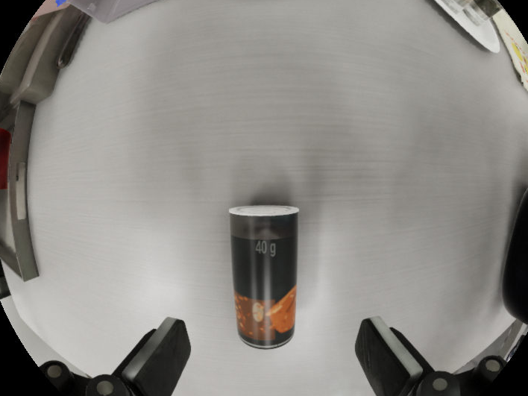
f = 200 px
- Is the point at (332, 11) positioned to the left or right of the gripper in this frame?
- Measured against the claw, the point at (332, 11) lies right.
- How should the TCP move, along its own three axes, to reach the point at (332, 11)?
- The fingertips will meet the point at (332, 11) after a gripper-frame move of 57 mm right, 230 mm up and 65 mm forward.
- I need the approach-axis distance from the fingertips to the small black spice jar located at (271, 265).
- Projected onto the approach axis, the distance from the fingertips to the small black spice jar located at (271, 265) comes to 25 mm.
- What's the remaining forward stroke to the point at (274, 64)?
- Along where the gripper points, the separation between its tips and the point at (274, 64) is 65 mm.
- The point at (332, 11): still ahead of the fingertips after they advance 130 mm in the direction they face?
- no
